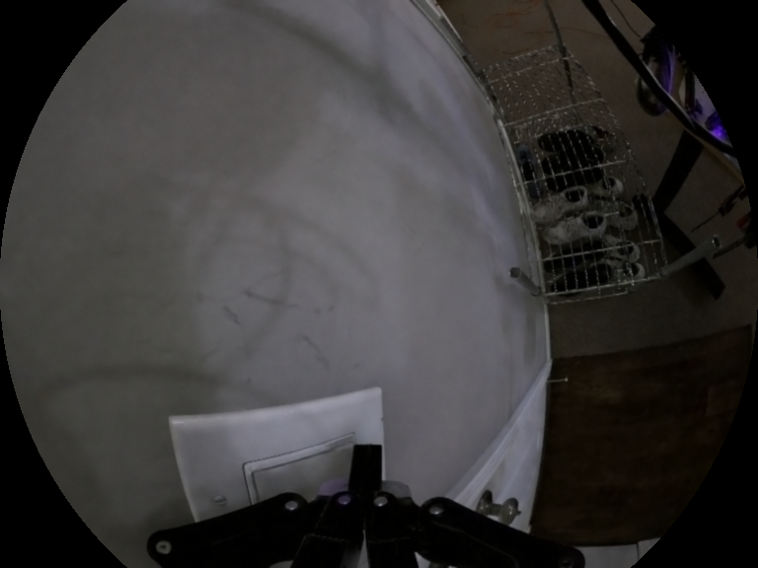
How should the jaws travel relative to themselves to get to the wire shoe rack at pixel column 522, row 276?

Right 24.3 cm, up 11.1 cm, forward 27.2 cm

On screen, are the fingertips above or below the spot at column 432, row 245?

Below

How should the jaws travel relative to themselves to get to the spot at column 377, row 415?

Right 0.5 cm, up 1.0 cm, forward 3.5 cm

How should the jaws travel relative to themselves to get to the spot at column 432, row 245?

Right 5.9 cm, up 13.3 cm, forward 13.6 cm

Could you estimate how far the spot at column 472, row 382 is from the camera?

27.7 cm

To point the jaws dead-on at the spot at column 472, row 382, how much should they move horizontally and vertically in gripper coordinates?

Right 11.5 cm, down 1.9 cm

